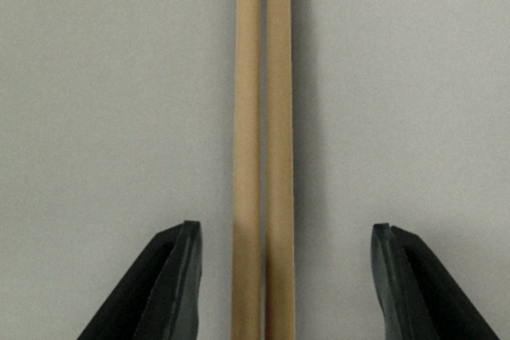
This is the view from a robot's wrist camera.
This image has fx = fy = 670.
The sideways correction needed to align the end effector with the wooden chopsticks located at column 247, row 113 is 0.9 cm to the left.
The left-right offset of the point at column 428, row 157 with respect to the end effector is 3.2 cm to the right.
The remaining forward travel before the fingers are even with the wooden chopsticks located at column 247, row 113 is 2.5 cm.
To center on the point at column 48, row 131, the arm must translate left.
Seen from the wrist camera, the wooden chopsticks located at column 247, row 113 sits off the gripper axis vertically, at 1.7 cm up.
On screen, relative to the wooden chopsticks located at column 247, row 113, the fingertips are lower.
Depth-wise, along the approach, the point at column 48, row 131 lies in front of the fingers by 3.7 cm.
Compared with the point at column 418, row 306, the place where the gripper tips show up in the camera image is higher.
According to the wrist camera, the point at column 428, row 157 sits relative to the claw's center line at 0.2 cm up.
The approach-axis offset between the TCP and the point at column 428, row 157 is 3.3 cm.
